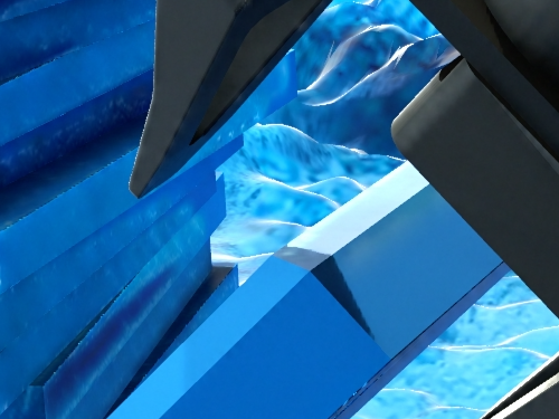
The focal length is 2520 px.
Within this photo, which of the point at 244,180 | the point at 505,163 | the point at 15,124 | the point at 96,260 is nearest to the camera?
the point at 505,163

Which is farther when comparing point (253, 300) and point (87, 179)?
point (87, 179)

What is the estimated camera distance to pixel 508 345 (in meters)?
1.75

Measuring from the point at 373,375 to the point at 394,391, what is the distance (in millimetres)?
1184

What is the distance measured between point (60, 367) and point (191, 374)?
853 mm

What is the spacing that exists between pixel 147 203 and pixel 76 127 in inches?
3.23

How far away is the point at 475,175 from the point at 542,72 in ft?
0.07

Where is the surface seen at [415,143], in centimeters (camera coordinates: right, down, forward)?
(2.3, -1.1, 42.1)

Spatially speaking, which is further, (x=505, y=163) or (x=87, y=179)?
(x=87, y=179)

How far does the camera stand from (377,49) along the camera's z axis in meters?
2.34

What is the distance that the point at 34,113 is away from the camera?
4.298 ft

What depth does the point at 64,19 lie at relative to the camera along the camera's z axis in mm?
1329

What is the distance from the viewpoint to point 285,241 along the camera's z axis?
1989mm

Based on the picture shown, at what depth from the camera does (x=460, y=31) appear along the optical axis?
1.343ft

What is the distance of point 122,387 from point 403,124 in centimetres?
104.9

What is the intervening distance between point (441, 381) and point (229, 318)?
47.69 inches

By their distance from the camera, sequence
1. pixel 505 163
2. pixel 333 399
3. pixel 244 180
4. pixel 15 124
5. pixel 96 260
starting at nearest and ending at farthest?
1. pixel 505 163
2. pixel 333 399
3. pixel 15 124
4. pixel 96 260
5. pixel 244 180

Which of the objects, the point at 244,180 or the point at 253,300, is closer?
the point at 253,300

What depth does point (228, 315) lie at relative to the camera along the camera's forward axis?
18.91 inches

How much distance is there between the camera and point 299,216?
6.700 feet

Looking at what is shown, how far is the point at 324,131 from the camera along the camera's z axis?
2.27 meters

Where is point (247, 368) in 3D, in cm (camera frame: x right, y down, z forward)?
(-0.6, 3.0, 47.6)

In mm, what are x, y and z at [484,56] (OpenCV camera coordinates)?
(33, -25, 409)
